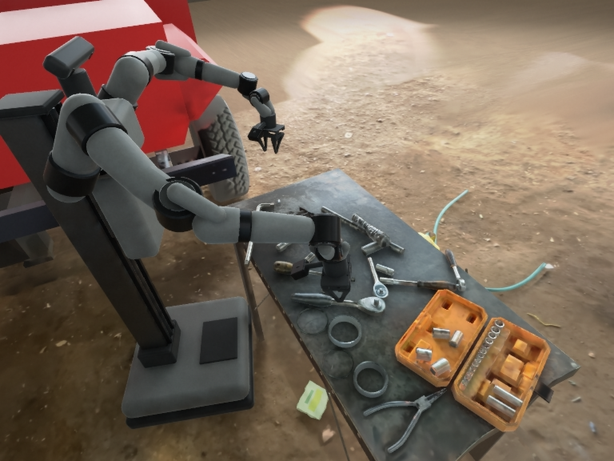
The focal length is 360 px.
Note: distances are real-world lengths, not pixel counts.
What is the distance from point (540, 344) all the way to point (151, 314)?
1.18 meters

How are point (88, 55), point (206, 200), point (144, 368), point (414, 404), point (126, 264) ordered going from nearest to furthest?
point (206, 200) → point (414, 404) → point (88, 55) → point (126, 264) → point (144, 368)

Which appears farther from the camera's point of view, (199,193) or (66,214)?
(66,214)

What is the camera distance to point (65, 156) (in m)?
0.71

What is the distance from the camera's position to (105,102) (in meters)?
0.88

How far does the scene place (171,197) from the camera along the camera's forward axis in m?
0.62

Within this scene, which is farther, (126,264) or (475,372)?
(126,264)

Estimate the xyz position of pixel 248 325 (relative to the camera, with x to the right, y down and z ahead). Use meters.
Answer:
(-0.270, 0.436, 1.641)

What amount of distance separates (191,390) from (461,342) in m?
0.99

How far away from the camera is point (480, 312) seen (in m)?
0.88

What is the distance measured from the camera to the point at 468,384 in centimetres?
75.0

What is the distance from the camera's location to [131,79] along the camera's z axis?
908 millimetres

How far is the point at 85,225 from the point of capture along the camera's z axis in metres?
0.98

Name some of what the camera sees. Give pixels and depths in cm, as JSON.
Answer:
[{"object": "open orange socket case", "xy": [520, 359], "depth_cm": 79.6}, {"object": "silver ratchet", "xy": [367, 305], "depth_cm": 91.9}, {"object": "pale green wrapper", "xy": [314, 404], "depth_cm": 143.7}]

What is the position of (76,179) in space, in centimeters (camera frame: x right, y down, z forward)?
(-47.5, -10.4, 73.5)

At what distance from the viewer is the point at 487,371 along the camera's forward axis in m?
0.77

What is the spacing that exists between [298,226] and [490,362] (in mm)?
524

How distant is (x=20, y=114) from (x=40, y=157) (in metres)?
0.11
